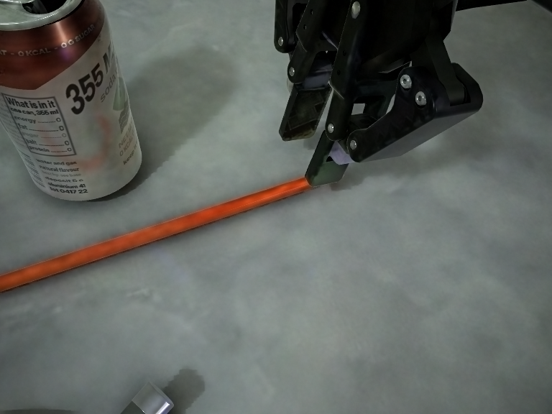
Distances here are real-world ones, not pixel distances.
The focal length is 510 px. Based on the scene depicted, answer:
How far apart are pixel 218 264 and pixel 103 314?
0.066 meters

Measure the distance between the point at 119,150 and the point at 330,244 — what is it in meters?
0.131

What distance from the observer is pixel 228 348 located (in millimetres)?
261

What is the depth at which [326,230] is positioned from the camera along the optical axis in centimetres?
30.5

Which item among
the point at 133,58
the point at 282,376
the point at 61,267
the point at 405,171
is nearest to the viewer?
the point at 282,376

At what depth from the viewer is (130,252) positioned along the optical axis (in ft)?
0.952

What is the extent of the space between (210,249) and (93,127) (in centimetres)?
9.2

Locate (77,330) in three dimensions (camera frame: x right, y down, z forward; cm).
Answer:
(-10.2, 6.3, 26.3)

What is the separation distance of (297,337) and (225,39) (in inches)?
9.81

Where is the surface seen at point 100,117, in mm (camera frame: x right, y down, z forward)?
(-88, -45, 257)

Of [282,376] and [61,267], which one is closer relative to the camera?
[282,376]

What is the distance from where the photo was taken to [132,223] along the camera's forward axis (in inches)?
11.87

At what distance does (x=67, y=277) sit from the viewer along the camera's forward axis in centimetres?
27.9

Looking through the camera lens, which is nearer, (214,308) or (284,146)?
(214,308)

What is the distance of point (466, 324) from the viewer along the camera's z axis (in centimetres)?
27.5

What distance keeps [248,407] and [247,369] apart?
0.059 ft

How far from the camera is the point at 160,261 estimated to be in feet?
0.944

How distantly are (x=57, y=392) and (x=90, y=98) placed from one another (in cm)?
14.1

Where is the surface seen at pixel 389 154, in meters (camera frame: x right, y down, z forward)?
(0.052, -0.024, 0.233)

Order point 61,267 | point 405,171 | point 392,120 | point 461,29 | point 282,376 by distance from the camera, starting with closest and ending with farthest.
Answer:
point 392,120 < point 282,376 < point 61,267 < point 405,171 < point 461,29

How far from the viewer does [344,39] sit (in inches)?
8.54

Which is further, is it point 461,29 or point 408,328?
point 461,29

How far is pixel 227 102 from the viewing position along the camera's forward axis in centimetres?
36.4
